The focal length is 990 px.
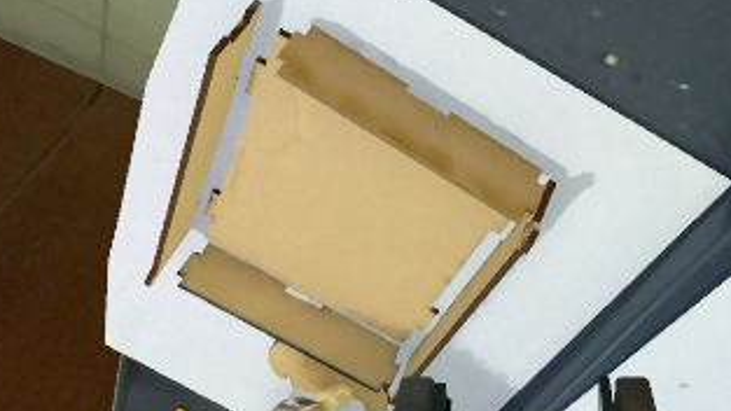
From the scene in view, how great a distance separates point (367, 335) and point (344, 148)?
0.103m

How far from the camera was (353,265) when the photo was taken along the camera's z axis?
358 mm

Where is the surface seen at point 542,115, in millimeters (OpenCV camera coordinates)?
(49, -25, 271)

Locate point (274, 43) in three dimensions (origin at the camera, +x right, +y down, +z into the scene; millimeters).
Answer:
(-26, -47, 292)

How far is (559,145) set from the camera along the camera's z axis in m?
0.277

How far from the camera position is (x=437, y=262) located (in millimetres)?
336

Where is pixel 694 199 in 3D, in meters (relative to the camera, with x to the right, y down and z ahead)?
(0.092, -0.001, 0.269)

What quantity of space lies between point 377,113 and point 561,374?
0.118 metres

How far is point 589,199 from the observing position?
287 millimetres

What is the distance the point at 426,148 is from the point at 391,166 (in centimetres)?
3.6

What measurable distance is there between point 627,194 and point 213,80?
0.121 metres

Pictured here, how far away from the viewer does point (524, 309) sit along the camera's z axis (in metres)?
0.340

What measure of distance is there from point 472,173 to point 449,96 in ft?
0.077

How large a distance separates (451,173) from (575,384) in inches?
4.01

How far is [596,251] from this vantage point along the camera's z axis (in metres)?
0.303

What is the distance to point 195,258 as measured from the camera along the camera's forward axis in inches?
15.21

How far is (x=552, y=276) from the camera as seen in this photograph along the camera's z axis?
1.053 ft

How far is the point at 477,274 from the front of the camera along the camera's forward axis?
329mm
